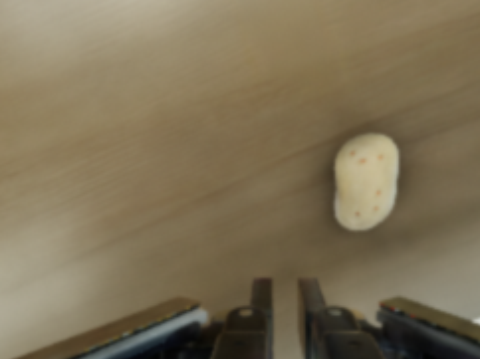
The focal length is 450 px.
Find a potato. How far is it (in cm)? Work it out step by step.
Location: (358, 179)
Edges: (366, 135), (366, 230)
Size in the image = 230 - 135 = 95 px
Actual size ≈ 5.6 cm
Depth = focal length × actual size / size in the image = 450 × 5.6 / 95 = 26.5 cm
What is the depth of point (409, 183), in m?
0.285
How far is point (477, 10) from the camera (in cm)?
25.0
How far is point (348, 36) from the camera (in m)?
0.255
